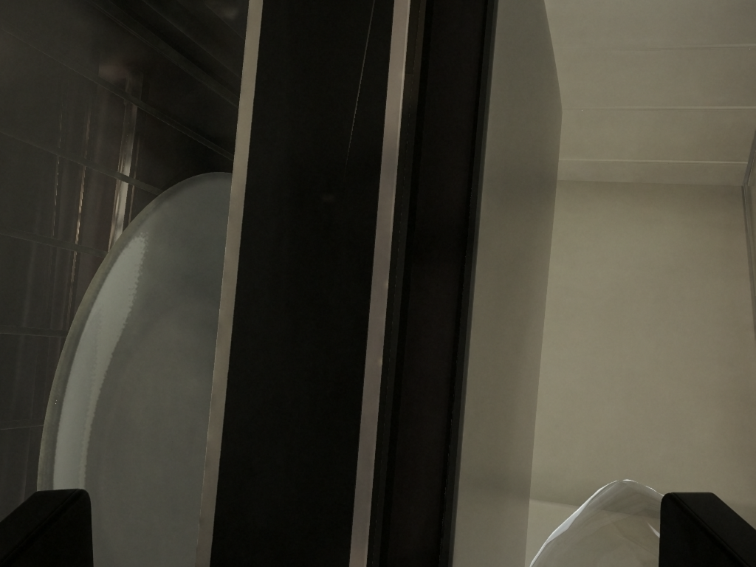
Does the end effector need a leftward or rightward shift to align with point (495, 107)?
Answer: To reach point (495, 107), the hand has to go right.
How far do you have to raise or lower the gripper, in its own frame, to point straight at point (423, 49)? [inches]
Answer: In the gripper's frame, the vertical correction needed to align with point (423, 49) is 3 in up.
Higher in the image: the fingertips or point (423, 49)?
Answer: Point (423, 49) is higher in the image.
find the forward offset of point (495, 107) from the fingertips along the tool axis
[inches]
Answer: The approach depth from the fingertips to point (495, 107) is about 2 in.
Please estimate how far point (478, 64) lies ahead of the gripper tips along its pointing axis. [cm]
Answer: The approach depth from the fingertips to point (478, 64) is about 4 cm.
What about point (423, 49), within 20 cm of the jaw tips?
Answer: Yes.
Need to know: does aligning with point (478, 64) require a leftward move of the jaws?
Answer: No.
